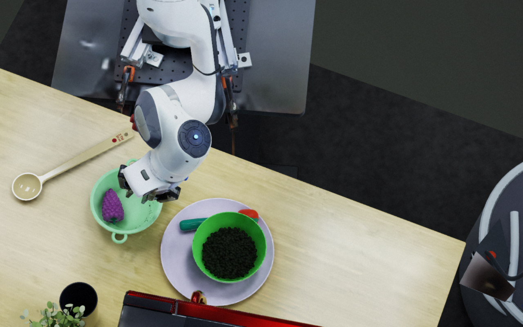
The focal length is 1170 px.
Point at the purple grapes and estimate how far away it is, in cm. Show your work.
Position in the image: (115, 211)
Endpoints: (102, 206), (122, 206)
Apparent size = 122 - 102 = 20 px
Real size ≈ 4.4 cm
Distance from the camera = focal length * real size / apparent size = 1170 * 4.4 / 20 = 257.4 cm
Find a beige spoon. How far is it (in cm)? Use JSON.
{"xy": [21, 188], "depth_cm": 259.1}
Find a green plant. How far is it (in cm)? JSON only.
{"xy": [60, 317], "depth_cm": 234.1}
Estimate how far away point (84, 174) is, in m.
2.613
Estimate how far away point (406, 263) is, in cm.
255.4
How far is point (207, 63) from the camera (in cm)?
222.1
